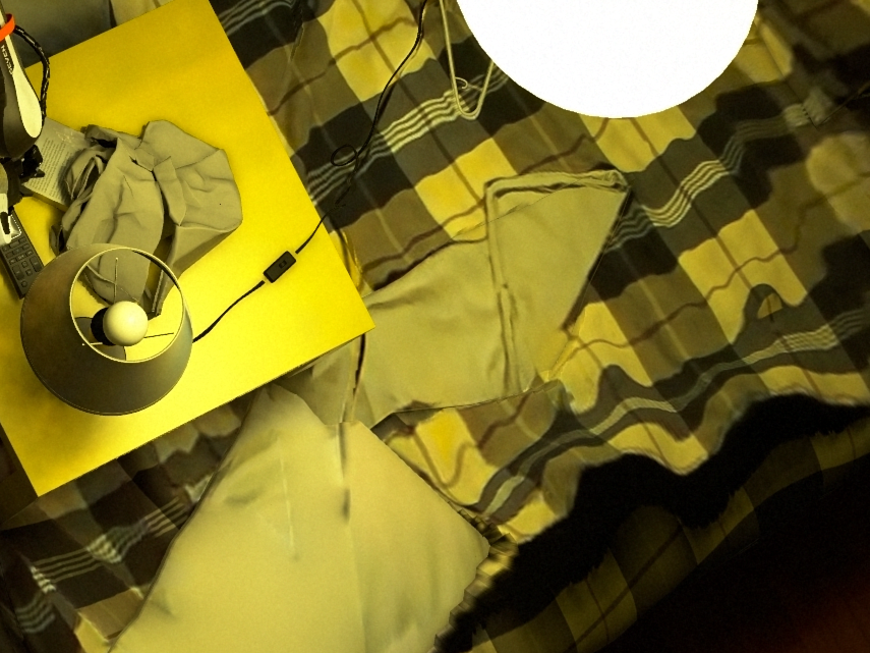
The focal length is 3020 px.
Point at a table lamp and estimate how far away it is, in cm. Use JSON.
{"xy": [61, 359], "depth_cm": 388.5}
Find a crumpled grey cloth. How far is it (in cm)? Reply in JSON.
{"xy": [203, 210], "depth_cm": 422.6}
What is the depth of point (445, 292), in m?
4.810
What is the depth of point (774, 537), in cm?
558.0
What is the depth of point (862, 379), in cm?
493.5
